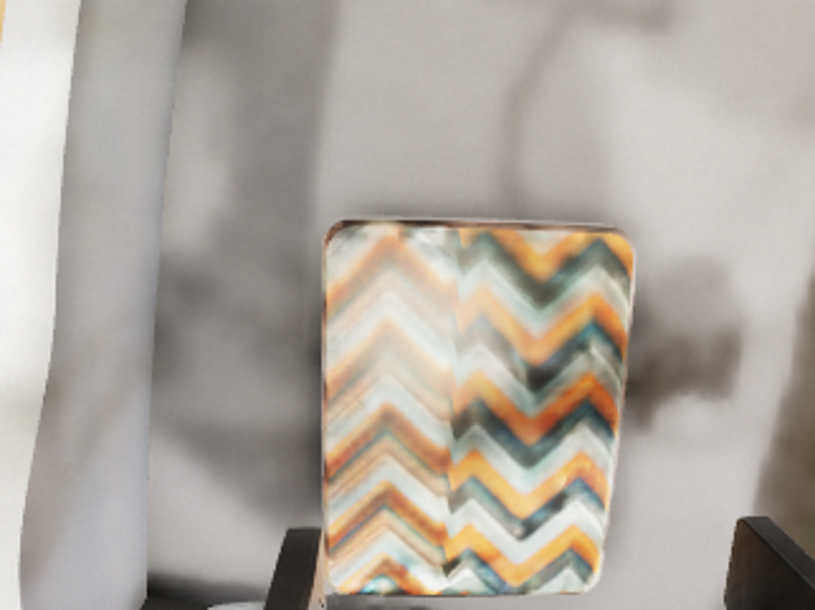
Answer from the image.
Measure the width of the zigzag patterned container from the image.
About 80 mm.
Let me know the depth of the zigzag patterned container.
About 205 mm.
